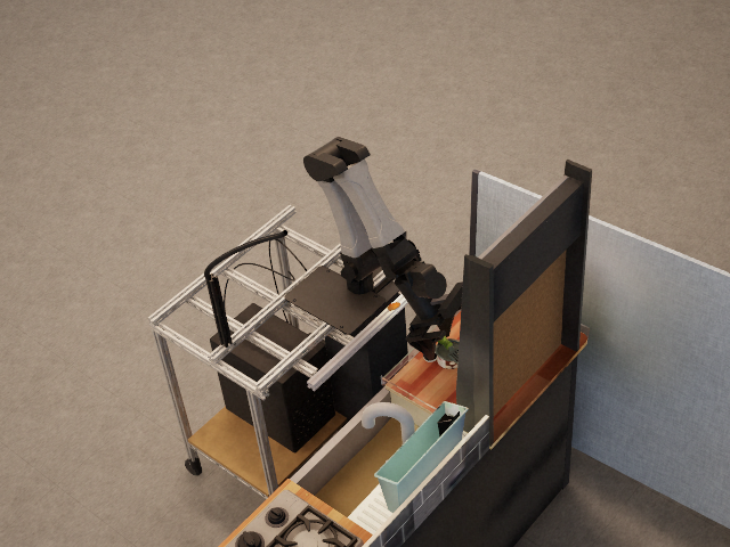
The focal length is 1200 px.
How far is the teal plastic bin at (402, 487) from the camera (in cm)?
235.0
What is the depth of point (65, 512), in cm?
311.2
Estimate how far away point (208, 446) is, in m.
3.018
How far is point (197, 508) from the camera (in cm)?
308.9
